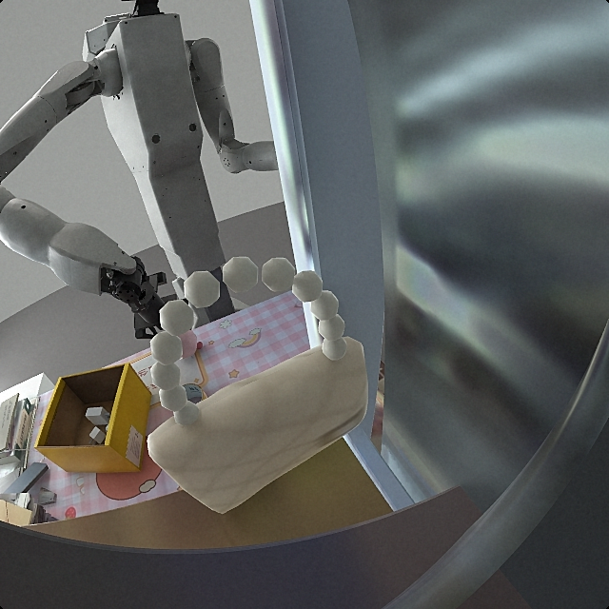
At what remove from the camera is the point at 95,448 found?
415 millimetres

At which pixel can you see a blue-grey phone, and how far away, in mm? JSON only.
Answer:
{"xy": [38, 467], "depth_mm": 444}

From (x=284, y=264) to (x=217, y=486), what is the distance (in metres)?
0.11

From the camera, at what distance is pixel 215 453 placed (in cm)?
10.5

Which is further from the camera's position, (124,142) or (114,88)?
(124,142)

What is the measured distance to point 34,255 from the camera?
37.8cm

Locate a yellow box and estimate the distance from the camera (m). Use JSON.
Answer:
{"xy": [75, 392], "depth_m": 0.595}

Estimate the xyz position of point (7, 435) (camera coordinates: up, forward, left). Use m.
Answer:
(-0.362, 0.458, 0.824)

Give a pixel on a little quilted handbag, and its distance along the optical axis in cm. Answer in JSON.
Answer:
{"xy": [325, 401], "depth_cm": 12.6}

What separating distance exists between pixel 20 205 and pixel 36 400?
65.4 cm

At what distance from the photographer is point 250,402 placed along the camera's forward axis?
0.11m

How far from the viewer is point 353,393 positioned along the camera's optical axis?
0.13m

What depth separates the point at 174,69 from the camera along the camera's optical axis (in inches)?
22.84

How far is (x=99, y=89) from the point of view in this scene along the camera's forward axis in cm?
53.9

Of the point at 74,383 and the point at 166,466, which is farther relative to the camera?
the point at 74,383

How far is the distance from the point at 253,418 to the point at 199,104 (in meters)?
1.08

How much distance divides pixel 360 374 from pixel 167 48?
927 mm

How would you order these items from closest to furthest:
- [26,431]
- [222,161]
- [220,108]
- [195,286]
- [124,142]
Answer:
[195,286] < [26,431] < [124,142] < [220,108] < [222,161]

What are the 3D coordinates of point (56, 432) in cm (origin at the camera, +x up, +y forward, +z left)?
(-30.3, 47.9, 58.8)

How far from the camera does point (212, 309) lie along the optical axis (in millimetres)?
1103
